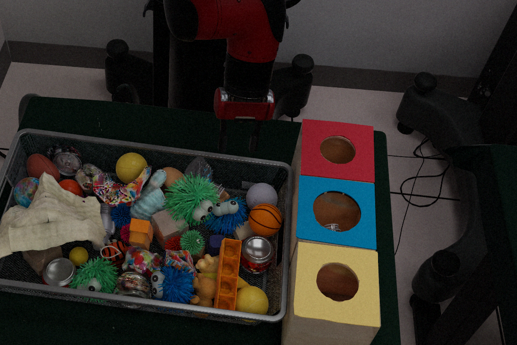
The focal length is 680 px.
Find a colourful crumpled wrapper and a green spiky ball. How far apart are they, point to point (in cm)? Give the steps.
Colourful crumpled wrapper: at (142, 260), depth ≈ 112.4 cm
Green spiky ball: at (186, 195), depth ≈ 120.1 cm
Difference across the image ≈ 12.4 cm
Depth difference = 120.1 − 112.4 = 7.7 cm
Distance = √(difference across the image² + depth difference²) = √(12.4² + 7.7²) = 14.6 cm
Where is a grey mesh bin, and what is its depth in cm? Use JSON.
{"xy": [11, 158], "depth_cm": 124.6}
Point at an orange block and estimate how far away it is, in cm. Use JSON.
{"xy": [223, 289], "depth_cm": 115.6}
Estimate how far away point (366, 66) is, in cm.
248.5
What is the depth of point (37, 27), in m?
2.408
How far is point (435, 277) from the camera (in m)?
1.864
